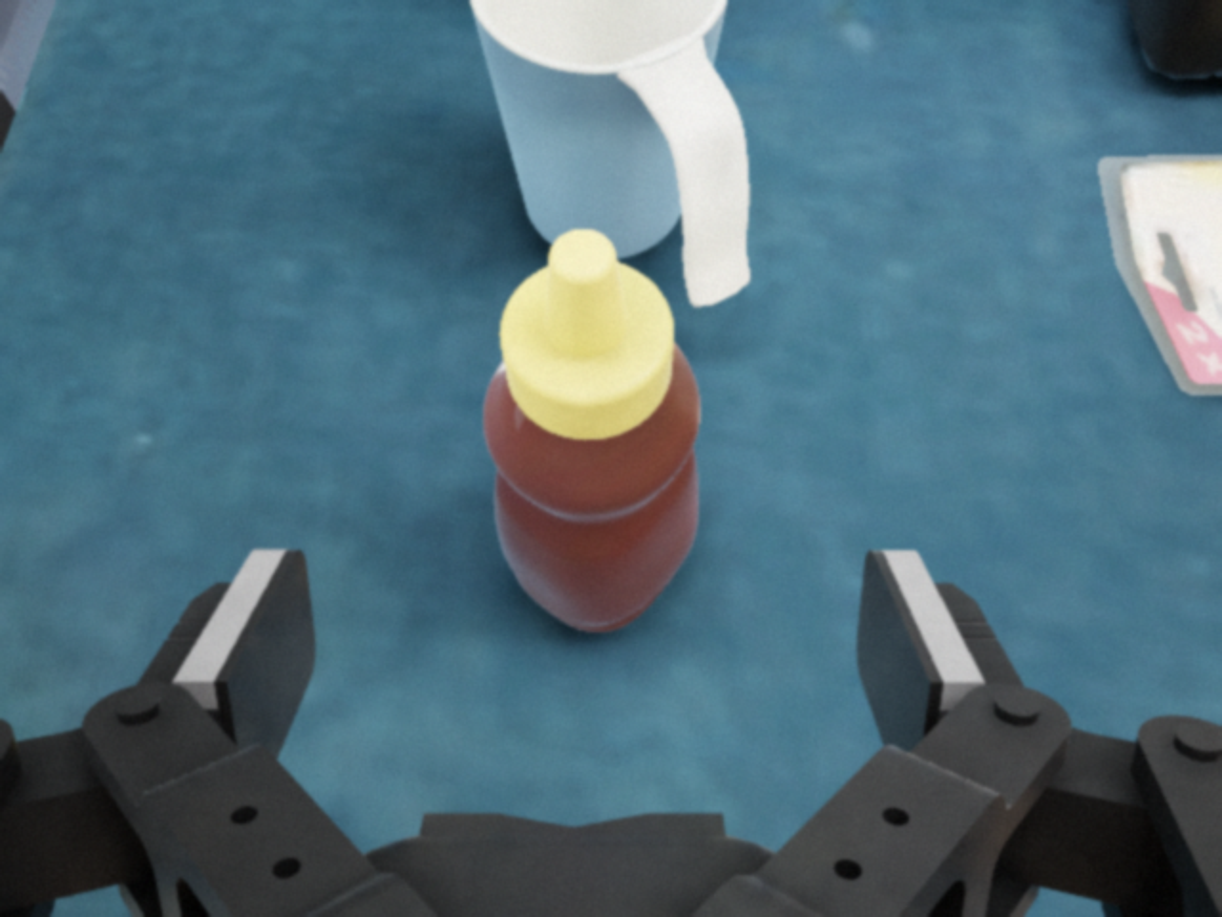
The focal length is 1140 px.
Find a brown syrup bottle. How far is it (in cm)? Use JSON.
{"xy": [589, 572], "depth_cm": 31.3}
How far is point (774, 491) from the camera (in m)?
0.387
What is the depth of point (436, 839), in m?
0.114
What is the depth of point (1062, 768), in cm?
12.9
